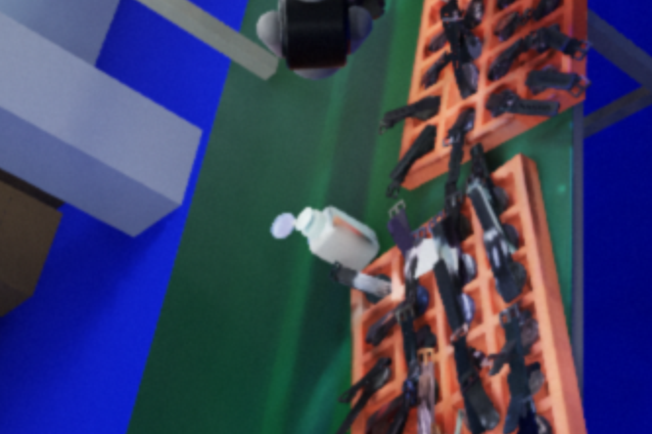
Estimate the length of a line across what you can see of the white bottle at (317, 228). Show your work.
True size ≈ 14.7 cm
Endpoints: (284, 213), (375, 255)
Size in the image = √((375 - 284)² + (255 - 213)²) = 100 px
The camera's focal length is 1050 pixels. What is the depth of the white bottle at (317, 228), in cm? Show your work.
Distance from the camera = focal length · true size / size in the image = 1050 · 14.7 / 100 = 154.3 cm
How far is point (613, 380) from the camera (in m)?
2.029
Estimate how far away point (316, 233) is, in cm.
150.7
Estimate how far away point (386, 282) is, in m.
1.423
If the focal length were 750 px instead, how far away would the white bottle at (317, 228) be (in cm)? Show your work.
Distance from the camera = focal length · true size / size in the image = 750 · 14.7 / 100 = 110.2 cm
